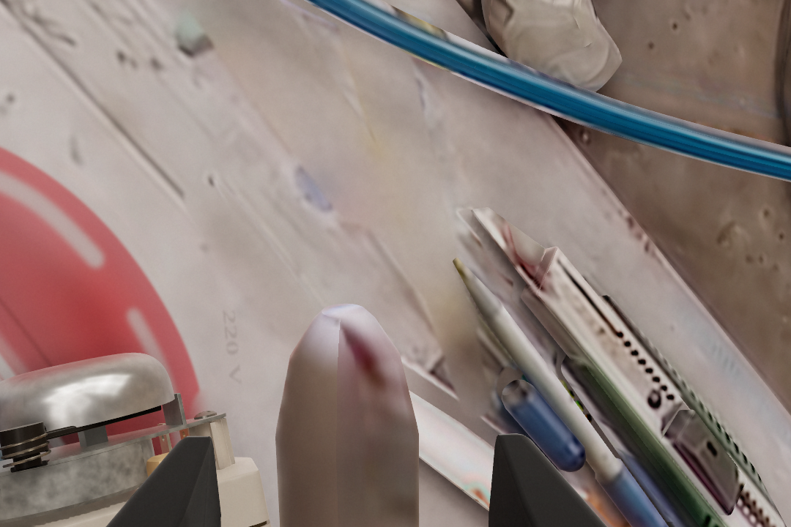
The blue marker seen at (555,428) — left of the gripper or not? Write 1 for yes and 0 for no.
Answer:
0
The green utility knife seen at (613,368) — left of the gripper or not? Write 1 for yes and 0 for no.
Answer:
0
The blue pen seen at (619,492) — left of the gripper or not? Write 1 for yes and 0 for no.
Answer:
0
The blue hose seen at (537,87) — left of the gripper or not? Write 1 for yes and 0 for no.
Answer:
0
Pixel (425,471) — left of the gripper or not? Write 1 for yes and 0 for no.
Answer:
0
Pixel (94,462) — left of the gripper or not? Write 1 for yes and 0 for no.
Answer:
1
